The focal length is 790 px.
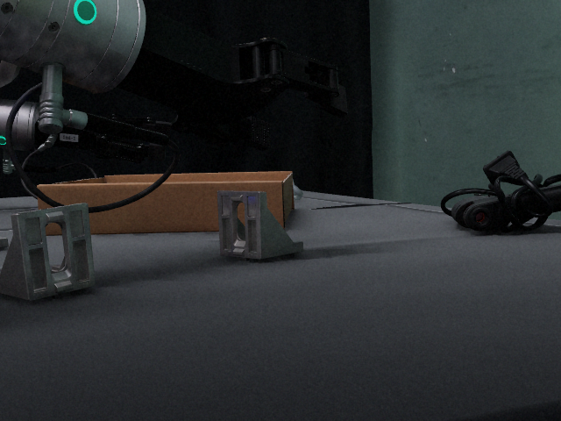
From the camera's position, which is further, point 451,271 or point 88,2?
point 451,271

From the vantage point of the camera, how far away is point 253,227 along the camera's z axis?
462mm

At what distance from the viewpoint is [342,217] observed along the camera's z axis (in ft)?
2.417

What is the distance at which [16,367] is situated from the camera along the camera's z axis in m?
0.244

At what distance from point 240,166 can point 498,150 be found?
1.864 ft

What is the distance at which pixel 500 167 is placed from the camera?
0.592m

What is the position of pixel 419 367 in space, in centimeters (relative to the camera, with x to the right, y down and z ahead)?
(4.0, 4.6, 22.7)

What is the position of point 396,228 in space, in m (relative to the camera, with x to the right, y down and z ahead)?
(0.093, 0.014, 0.626)

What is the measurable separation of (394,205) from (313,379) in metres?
0.636

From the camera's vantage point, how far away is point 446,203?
1321 mm

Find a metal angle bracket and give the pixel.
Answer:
(38, 281)

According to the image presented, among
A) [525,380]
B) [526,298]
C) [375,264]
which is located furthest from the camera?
[375,264]

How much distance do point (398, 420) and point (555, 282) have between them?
20.8 cm

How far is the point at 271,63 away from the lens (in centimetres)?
43.7

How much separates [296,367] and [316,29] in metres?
1.297

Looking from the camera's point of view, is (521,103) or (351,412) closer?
(351,412)

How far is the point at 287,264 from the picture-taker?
1.471ft

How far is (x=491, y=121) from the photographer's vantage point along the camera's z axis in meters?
1.198
